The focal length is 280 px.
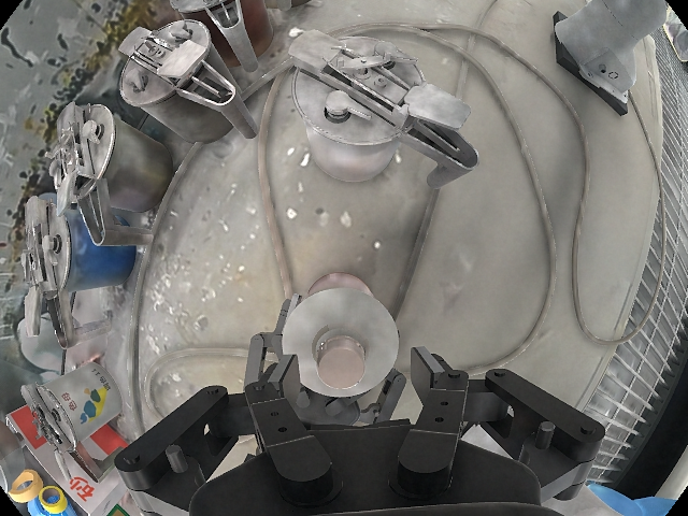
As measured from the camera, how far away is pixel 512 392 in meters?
0.079

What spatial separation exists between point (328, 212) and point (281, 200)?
0.199 ft

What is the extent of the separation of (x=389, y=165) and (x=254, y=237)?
0.630 ft

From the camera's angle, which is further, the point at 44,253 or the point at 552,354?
the point at 552,354

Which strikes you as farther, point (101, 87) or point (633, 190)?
point (633, 190)

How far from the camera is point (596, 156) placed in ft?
1.139

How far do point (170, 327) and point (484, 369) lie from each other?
0.443 metres

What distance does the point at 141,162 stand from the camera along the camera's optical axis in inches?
10.33

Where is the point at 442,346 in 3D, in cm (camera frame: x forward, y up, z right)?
(34.9, -11.8, 13.0)

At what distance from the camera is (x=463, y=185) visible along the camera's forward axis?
34.4 cm

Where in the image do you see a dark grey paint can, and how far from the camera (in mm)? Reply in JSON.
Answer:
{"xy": [200, 91], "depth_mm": 215}

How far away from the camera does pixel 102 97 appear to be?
0.234m

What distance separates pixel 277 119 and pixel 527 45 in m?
0.471

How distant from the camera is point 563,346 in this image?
35.4 centimetres

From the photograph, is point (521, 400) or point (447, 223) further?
point (447, 223)

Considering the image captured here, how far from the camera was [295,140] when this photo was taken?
338mm

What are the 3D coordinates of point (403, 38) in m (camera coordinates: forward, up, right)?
(0.337, 0.336, 0.091)

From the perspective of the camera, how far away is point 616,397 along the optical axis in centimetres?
40.5

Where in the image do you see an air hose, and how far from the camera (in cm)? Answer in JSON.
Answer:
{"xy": [501, 99], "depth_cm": 33.0}
